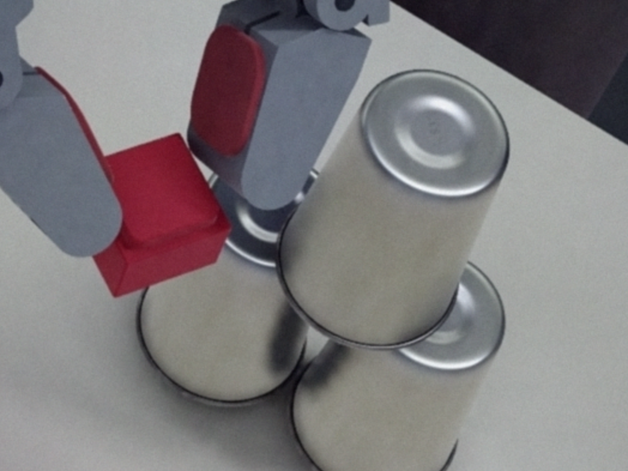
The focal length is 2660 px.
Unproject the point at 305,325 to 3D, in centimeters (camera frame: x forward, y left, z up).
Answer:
(89.5, 0.3, -3.0)

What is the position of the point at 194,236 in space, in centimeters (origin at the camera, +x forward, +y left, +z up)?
(69.6, 3.1, 0.0)

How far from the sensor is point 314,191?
0.82 meters

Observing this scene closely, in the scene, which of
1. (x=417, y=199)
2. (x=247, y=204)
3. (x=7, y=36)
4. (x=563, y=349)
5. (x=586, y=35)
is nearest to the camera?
(x=7, y=36)

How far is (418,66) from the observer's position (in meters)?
1.01

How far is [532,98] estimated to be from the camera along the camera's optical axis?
39.84 inches

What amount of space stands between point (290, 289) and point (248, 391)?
0.08 meters

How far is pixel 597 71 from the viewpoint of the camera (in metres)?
1.33

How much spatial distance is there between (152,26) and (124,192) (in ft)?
0.99

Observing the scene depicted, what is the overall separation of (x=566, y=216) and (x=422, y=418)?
149 millimetres

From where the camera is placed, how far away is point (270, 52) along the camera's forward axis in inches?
26.62

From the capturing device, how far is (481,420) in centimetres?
93.6

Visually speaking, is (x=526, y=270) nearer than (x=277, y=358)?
No

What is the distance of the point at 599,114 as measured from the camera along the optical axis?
1672mm

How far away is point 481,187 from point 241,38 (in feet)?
0.41

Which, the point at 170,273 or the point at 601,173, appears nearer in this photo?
the point at 170,273

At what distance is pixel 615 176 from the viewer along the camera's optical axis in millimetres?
1003
